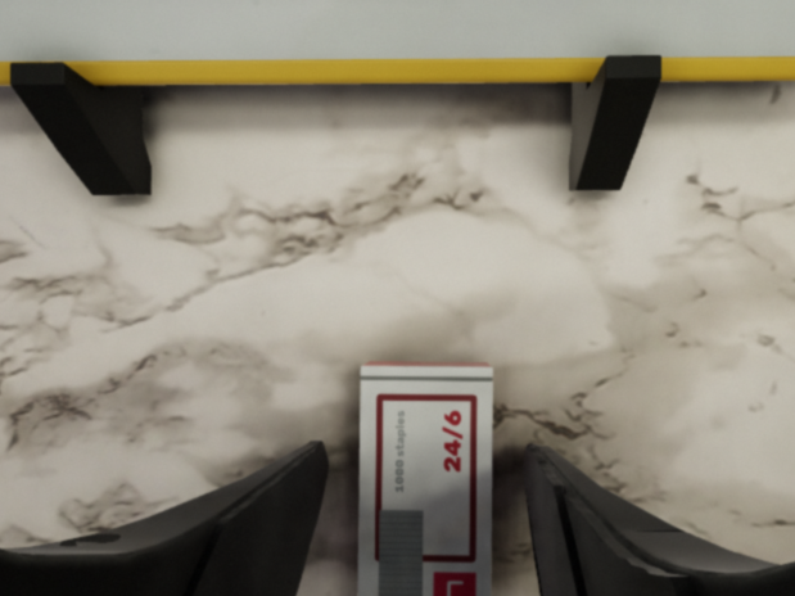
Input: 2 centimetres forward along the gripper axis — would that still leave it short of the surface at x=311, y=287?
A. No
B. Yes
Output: B.
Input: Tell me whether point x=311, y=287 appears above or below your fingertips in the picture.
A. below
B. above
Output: B.
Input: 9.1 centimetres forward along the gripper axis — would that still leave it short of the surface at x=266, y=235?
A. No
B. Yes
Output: A.
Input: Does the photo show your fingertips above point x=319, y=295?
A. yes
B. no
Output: B.
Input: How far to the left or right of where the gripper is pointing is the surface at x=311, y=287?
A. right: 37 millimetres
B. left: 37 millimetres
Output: B.
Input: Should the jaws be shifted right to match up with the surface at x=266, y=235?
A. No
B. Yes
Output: A.
